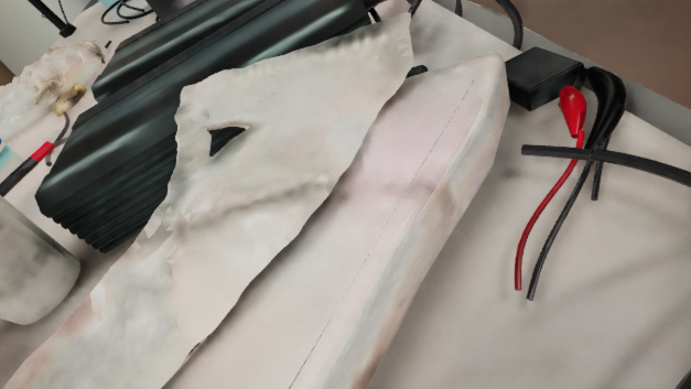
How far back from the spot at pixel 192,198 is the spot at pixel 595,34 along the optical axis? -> 0.057 meters
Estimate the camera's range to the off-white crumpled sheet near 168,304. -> 0.134 meters
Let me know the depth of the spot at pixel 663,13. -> 0.202 meters
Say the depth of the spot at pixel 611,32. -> 0.208 meters
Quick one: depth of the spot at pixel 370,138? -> 0.170 meters
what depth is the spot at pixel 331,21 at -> 0.243 meters
